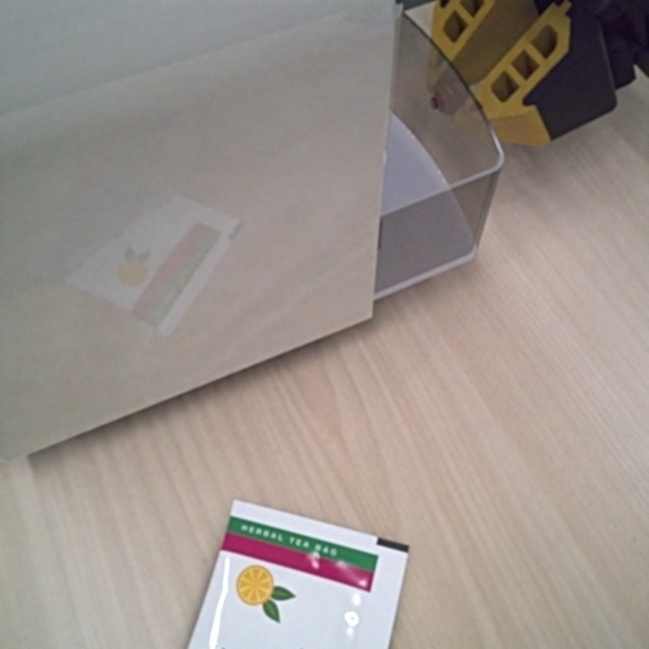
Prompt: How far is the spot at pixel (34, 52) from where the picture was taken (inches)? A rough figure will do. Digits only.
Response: 6

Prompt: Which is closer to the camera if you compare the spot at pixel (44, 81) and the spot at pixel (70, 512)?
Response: spot at pixel (44, 81)

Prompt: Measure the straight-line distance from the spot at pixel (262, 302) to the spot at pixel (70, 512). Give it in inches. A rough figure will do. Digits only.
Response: 5

